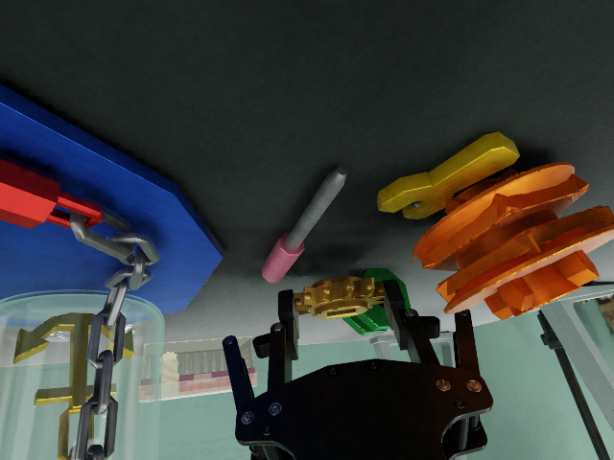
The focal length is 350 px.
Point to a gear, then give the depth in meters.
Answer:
[334,289], 0.171 meters

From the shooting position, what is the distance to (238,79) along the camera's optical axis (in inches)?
3.02

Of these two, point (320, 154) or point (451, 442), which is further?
point (451, 442)

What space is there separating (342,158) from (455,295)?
0.193 ft

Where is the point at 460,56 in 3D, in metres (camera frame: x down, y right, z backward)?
(-0.039, 0.034, -0.079)

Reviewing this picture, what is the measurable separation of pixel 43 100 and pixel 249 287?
0.160 m

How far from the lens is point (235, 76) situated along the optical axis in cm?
7.6

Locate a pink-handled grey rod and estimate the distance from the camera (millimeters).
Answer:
(332, 183), 110 millimeters

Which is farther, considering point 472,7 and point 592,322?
point 592,322

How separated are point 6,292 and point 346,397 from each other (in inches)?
6.13

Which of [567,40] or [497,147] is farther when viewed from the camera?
[497,147]

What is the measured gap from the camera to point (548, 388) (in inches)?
43.33

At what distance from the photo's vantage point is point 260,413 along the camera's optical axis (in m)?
0.126

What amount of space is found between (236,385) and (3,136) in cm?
11.0

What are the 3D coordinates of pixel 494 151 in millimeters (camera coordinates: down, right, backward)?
(-23, 55, -104)

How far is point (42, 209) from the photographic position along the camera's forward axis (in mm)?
82

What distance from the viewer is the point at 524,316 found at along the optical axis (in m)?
1.198

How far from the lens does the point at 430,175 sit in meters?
0.120

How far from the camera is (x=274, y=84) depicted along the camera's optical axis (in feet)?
0.260

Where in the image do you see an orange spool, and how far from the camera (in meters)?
(535, 269), 0.111 meters
